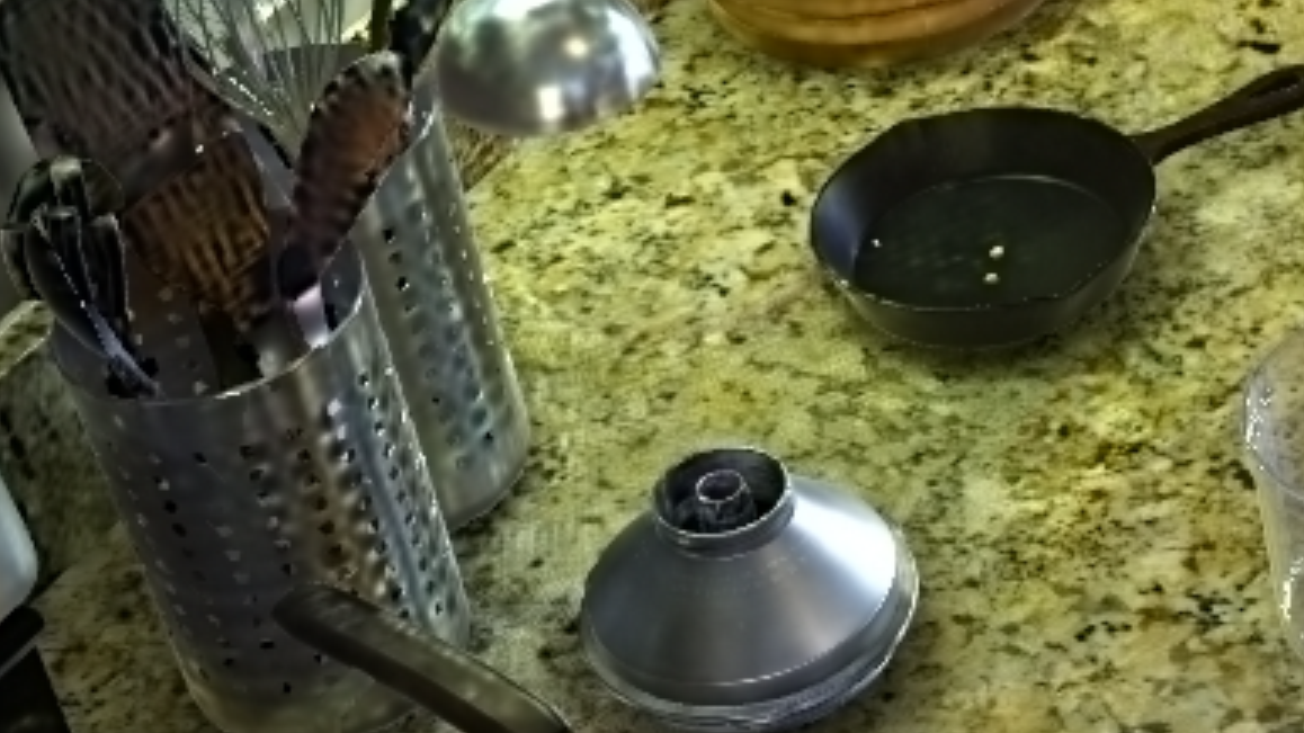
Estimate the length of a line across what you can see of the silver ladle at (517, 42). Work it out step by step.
Actual span ≈ 7.6 cm
Opposite edges: (459, 4), (621, 111)
Apparent span = √((621 - 459)² + (111 - 4)²) = 194 px
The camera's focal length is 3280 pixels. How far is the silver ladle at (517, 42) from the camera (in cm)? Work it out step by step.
Depth = focal length × actual span / apparent span = 3280 × 7.6 / 194 = 128.5 cm
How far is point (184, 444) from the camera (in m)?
1.212
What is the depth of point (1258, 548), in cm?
133.8
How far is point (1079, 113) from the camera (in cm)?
158.1
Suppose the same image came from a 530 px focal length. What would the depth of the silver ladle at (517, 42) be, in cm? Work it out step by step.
Depth = focal length × actual span / apparent span = 530 × 7.6 / 194 = 20.8 cm
